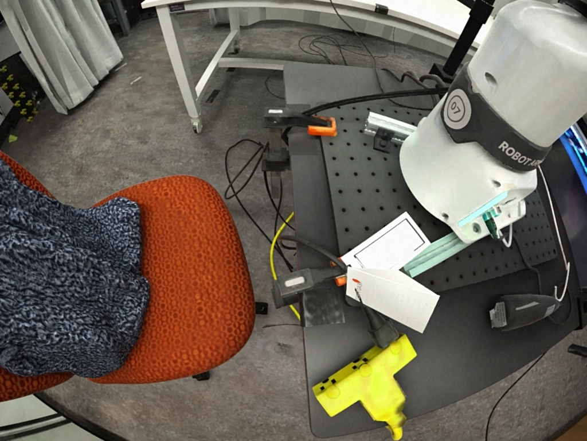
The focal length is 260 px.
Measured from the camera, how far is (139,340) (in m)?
0.462

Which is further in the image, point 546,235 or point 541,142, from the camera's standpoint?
point 546,235

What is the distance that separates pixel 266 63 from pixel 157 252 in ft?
4.019

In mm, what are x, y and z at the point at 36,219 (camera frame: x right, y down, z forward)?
(-457, -2, 293)

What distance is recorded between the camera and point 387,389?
0.686ft

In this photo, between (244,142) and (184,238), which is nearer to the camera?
(184,238)

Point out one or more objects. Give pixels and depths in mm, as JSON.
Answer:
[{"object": "orange chair", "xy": [202, 333], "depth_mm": 481}, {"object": "dark grey cord", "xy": [320, 251], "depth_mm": 259}, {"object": "yellow power outlet splitter", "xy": [360, 379], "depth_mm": 211}]

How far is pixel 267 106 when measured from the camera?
1407 millimetres

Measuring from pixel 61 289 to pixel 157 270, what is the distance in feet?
0.839

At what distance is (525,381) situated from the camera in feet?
2.733

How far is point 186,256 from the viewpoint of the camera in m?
0.561

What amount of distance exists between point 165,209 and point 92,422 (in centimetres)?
118.5

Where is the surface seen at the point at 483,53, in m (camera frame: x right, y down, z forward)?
(0.155, -0.136, 0.136)

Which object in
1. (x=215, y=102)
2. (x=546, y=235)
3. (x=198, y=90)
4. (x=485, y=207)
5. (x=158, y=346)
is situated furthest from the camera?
(x=215, y=102)

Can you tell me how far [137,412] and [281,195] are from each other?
1206 mm

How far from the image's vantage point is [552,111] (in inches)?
4.16

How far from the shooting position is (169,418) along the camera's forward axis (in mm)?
758

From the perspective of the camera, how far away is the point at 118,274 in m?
0.431
